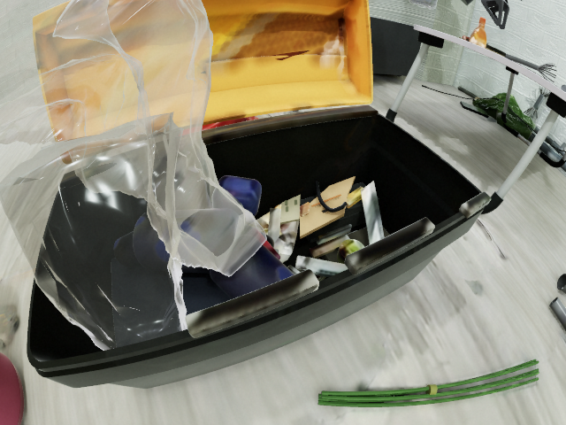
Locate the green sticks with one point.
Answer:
(343, 397)

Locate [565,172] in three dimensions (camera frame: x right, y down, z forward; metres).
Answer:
(1.065, -0.152, 0.543)

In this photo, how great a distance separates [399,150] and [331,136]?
8.1cm

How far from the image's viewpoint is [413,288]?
0.907 feet

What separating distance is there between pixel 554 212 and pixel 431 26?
0.911m

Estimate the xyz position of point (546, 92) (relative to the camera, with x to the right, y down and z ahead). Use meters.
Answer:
(1.055, -0.481, 0.564)

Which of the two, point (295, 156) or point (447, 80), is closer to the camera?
point (295, 156)

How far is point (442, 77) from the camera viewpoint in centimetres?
99.8

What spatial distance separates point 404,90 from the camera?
1.544 ft

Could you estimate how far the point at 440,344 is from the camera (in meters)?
0.223

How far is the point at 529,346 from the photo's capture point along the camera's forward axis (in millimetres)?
197

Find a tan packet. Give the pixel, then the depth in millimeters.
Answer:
(318,216), 284 millimeters

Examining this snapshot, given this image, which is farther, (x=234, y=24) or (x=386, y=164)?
(x=386, y=164)

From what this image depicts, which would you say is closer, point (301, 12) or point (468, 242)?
point (301, 12)

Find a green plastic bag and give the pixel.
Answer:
(512, 123)

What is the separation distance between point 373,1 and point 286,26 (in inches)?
49.48

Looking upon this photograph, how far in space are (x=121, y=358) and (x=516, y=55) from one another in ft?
4.725

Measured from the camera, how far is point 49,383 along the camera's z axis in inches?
6.32

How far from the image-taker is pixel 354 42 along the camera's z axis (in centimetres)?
27.5

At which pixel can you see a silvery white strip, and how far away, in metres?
(373, 217), 0.297 metres

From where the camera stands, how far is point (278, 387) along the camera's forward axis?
0.663ft
